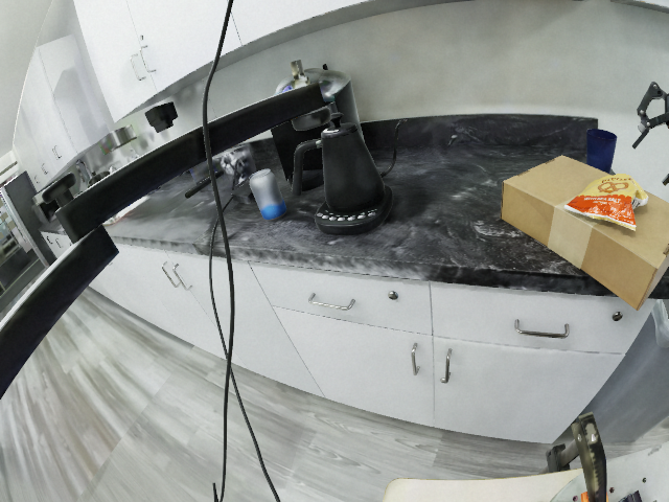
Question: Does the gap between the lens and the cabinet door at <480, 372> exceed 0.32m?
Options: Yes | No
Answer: Yes

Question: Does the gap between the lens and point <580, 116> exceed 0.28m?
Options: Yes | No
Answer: Yes

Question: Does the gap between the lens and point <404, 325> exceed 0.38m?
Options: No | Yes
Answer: Yes

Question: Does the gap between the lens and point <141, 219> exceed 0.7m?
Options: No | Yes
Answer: Yes

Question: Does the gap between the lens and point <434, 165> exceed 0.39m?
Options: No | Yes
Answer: Yes

